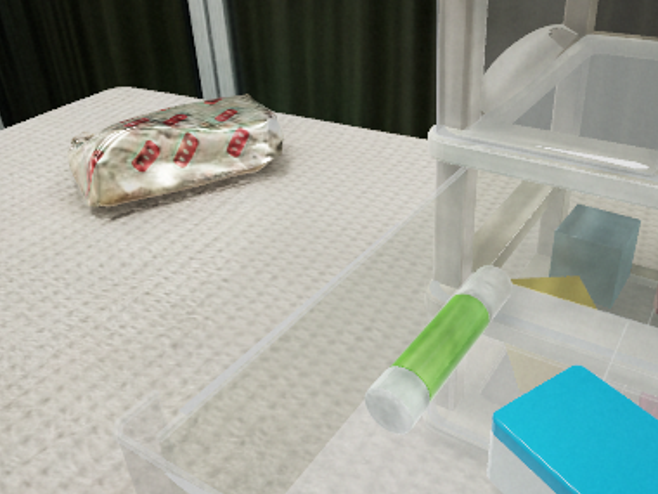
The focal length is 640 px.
- Euclidean the silver snack pack at (234, 136)–the green cylinder at (419, 368): 33 cm.
- the green cylinder at (419, 368) depth from viewpoint: 18 cm.
- estimated depth of pixel (232, 28): 69 cm.
- the silver snack pack at (234, 136) distance from lens: 47 cm.
- pixel (639, 481) observed depth: 13 cm.
- pixel (593, 467) depth (from camera): 14 cm.
- pixel (258, 2) vs pixel (560, 435) depth delta: 53 cm.
